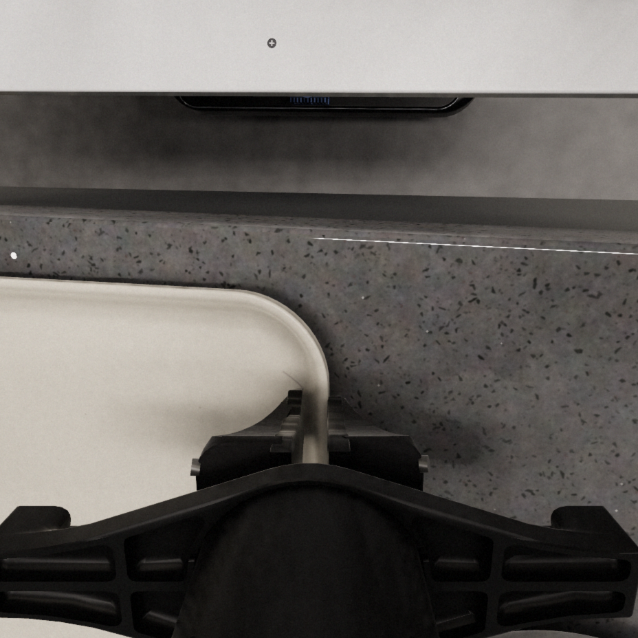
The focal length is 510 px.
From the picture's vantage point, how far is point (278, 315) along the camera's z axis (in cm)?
19.8

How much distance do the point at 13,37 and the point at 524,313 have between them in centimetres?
32.9

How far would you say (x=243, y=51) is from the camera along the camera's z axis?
28.5 centimetres

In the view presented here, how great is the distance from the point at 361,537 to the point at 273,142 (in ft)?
3.42

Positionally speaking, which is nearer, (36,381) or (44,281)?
(44,281)

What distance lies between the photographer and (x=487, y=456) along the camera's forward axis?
219 millimetres

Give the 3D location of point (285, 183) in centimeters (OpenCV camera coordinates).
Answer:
(-7.0, -28.4, 107.8)

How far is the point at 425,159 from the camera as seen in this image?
100.6 cm

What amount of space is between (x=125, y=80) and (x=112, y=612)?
10.99 inches

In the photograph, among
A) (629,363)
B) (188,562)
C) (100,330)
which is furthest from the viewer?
(100,330)

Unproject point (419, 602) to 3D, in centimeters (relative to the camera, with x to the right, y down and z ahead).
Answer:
(2.0, 5.6, 10.3)

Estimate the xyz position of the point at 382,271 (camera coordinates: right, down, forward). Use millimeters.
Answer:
(26, -19, 207)

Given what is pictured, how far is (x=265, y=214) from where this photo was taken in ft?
1.83

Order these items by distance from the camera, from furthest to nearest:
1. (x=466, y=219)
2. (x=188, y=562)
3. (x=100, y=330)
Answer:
1. (x=466, y=219)
2. (x=100, y=330)
3. (x=188, y=562)

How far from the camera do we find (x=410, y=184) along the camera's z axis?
3.362ft

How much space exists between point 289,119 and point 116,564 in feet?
3.36

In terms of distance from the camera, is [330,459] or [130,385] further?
[130,385]

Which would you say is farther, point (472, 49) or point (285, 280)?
point (472, 49)

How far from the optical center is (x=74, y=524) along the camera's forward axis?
0.28m

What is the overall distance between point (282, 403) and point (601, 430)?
128mm

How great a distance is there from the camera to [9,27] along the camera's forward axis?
30.7 cm

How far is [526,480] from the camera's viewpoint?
0.22m

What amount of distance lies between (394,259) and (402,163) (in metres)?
0.87
